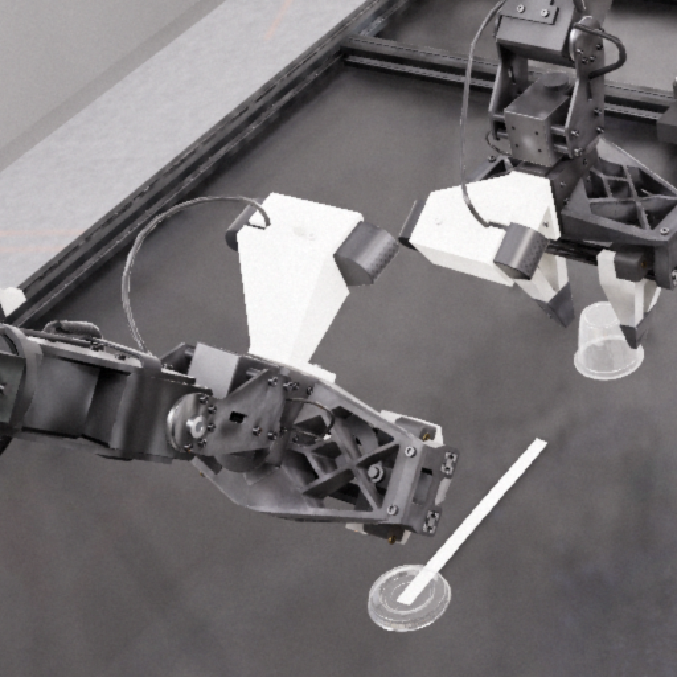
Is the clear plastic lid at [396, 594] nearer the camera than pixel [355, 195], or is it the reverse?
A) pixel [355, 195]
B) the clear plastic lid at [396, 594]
B
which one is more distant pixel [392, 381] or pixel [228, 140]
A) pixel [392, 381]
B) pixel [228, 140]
B
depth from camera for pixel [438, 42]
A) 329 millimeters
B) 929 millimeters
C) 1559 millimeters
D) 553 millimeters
C
